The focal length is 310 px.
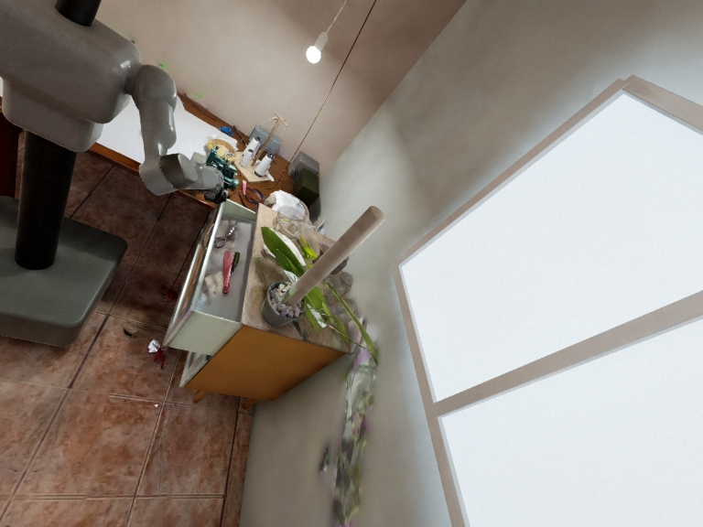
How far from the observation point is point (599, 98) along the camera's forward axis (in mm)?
883

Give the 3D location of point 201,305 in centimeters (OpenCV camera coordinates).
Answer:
(-59.9, 16.7, 123.3)

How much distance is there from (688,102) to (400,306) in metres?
0.932

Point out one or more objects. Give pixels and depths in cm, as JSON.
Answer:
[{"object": "dark green box", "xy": [303, 183], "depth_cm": 205.6}, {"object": "potted plant", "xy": [289, 302], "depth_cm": 113.1}, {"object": "beige square slab", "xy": [249, 170], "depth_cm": 197.3}, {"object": "drawer", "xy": [200, 330], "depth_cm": 116.8}]

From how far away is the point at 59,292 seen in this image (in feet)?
4.577

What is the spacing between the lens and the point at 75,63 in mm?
811

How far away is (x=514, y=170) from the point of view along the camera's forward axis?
3.337 feet

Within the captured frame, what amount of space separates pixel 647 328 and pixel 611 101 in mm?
652

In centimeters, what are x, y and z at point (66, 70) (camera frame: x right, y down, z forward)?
(-75.9, -51.3, 82.1)

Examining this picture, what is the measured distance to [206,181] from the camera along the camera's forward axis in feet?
3.331

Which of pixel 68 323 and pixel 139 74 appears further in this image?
pixel 68 323

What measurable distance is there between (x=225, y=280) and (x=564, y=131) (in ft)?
4.379

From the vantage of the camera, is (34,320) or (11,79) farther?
(34,320)

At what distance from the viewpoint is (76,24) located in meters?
0.807

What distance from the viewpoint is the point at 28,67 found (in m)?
0.808

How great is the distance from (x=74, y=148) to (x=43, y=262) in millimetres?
705

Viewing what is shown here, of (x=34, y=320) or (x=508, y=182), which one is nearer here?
(x=508, y=182)

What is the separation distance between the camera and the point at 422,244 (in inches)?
48.51
